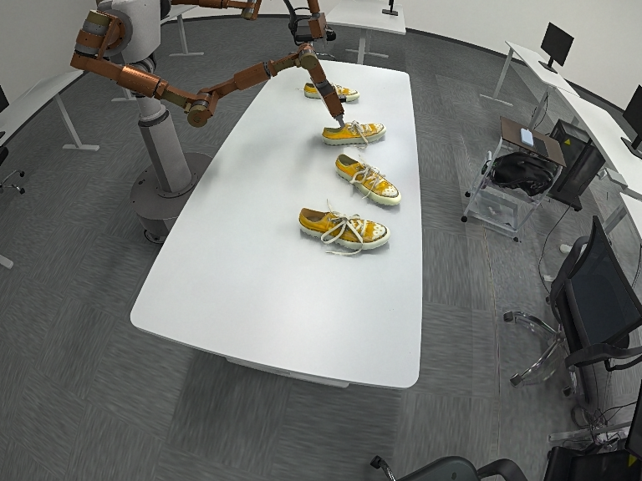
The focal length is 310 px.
[request] If you measured straight from the point at (575, 320) to the yellow sneaker near (313, 218) with a ruler, what would you get?
[reply] 1.150 m.
[request] Depth of the point at (380, 93) from the viewer?
[reply] 1.378 m.
[request] In this image, which is closer: the point at (575, 320) or the point at (394, 421)?
[reply] The point at (575, 320).
[request] Can you tell me which is farther away, the yellow sneaker near (313, 218) or the point at (368, 453)?
[reply] The point at (368, 453).
[request] What is the distance between the camera and the office chair near (605, 313)?
[reply] 0.820 m.
[request] From where this photo was taken, how far away is the point at (371, 198)?
[reply] 0.926 m.
